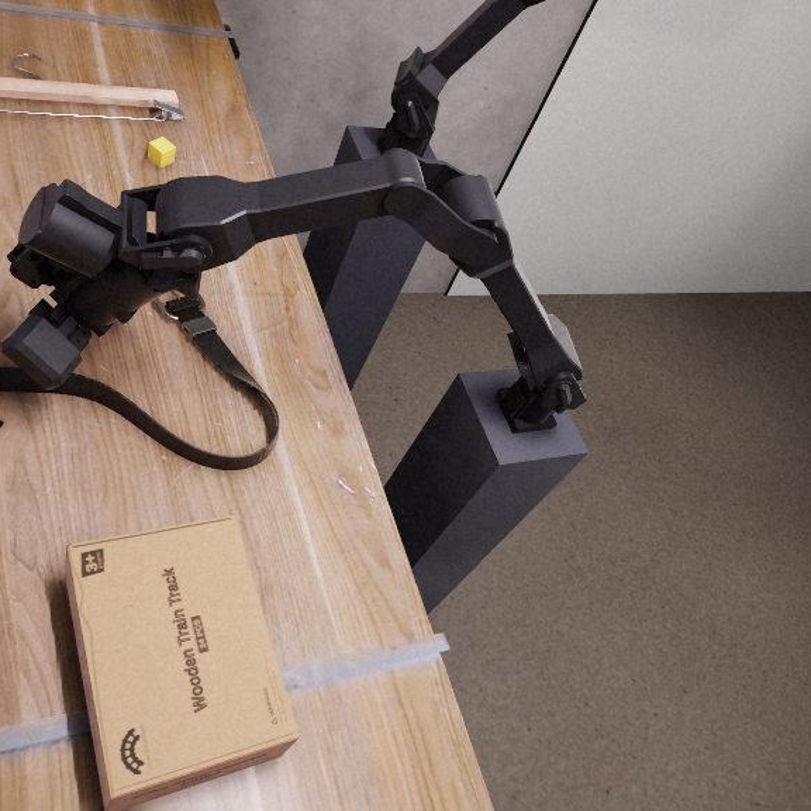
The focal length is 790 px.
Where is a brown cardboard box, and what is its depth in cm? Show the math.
Position in the image: (152, 680)
Edges: (157, 528), (203, 782)
Size in pixels = √((203 − 157)² + (782 − 528)²) = 258 px
Actual size ≈ 21.0 cm
Distance = focal length × actual size ÷ size in pixels = 790 × 21.0 ÷ 258 = 64.3 cm
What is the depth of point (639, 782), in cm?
171.4
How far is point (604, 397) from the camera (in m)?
2.396
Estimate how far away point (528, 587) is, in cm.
191.1
